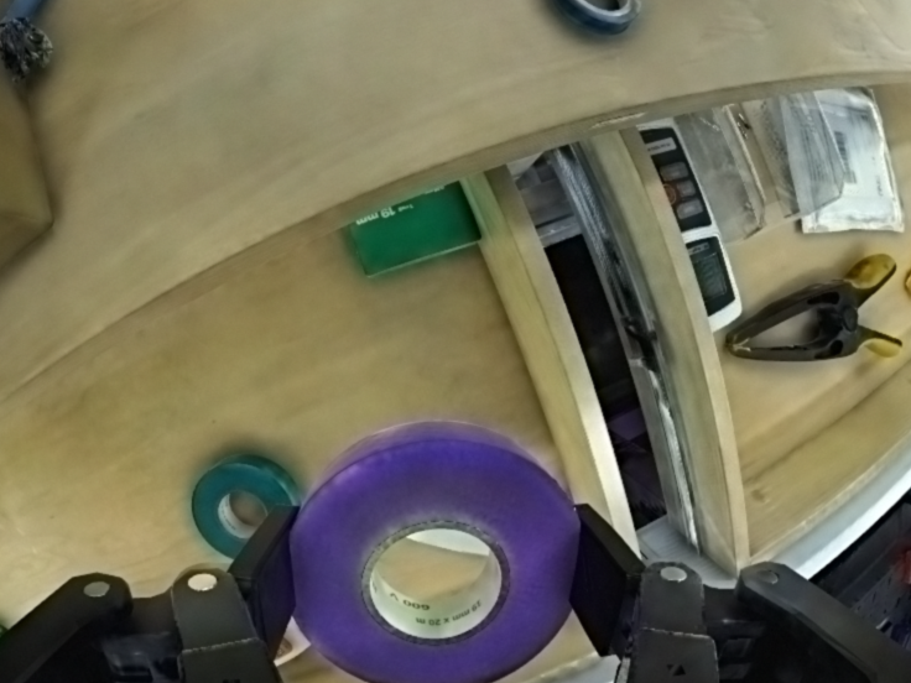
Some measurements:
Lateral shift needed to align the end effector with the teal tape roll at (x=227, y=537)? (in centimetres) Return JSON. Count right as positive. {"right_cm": -12.8}
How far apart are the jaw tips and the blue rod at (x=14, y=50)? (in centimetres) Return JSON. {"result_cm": 23.4}
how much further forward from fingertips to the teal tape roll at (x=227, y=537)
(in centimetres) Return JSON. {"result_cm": 15.9}
